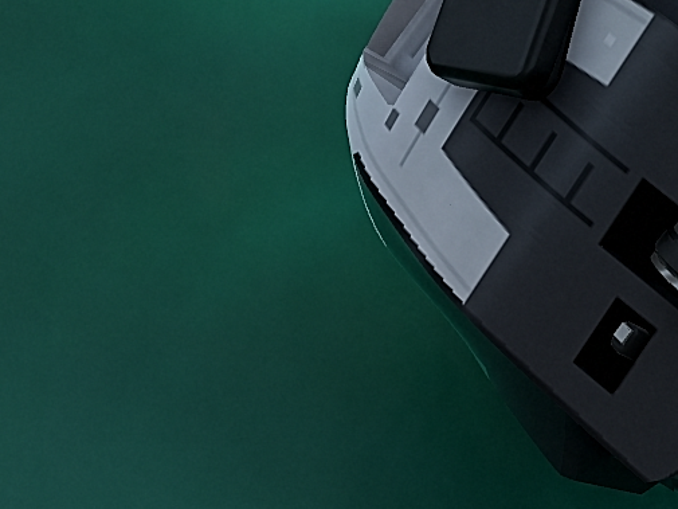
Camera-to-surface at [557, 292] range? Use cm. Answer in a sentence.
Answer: The distance from the camera to the surface at [557, 292] is 51.4 centimeters.
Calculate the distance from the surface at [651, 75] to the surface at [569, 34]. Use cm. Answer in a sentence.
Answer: distance from the surface at [651, 75] to the surface at [569, 34] is roughly 1.5 centimeters
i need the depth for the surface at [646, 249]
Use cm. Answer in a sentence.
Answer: From the viewpoint of this photo, the surface at [646, 249] is 51.4 centimeters away.
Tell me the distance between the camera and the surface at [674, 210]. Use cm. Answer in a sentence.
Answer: The scene depth at the surface at [674, 210] is 51.2 centimeters.
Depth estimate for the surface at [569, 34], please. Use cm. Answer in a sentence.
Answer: Along the camera's viewing axis, the surface at [569, 34] is 51.5 centimeters out.
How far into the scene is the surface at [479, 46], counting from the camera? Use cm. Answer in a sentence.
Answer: The depth of the surface at [479, 46] is 51.8 centimeters.
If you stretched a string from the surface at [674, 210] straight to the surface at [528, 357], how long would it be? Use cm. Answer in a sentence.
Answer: The surface at [528, 357] lies at a distance from the surface at [674, 210] of about 2.9 centimeters.
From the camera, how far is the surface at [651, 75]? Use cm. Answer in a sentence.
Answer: In camera coordinates, the surface at [651, 75] has a depth of 50.7 centimeters.
